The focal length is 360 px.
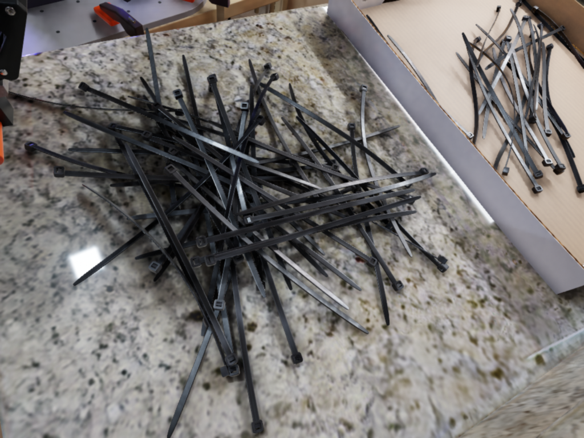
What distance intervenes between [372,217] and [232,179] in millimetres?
125

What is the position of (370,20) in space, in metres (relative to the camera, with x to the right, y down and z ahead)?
(0.096, -0.241, 0.434)

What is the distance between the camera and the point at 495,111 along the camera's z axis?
0.42 m

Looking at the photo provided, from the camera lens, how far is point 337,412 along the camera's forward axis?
0.25m

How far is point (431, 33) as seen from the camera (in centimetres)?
47.1

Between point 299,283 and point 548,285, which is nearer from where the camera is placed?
point 299,283

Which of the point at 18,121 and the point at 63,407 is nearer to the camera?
the point at 63,407

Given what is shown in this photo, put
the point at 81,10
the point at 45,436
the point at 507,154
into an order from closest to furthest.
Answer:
the point at 45,436, the point at 507,154, the point at 81,10

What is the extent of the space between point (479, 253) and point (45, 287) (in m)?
0.36

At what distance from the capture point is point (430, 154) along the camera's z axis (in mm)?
376

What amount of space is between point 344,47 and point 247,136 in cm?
21.4

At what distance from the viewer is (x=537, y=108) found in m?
0.43

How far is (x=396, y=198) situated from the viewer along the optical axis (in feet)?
1.13

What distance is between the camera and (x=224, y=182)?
303 mm

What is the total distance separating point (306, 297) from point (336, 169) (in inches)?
4.83

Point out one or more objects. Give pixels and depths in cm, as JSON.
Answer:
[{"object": "black zip tie", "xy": [425, 171], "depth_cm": 35.6}, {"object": "black plastic straps", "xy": [231, 170], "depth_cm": 30.1}]

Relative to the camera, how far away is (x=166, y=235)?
0.917 feet

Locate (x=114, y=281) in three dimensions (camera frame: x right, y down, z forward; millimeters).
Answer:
(-134, 47, 270)
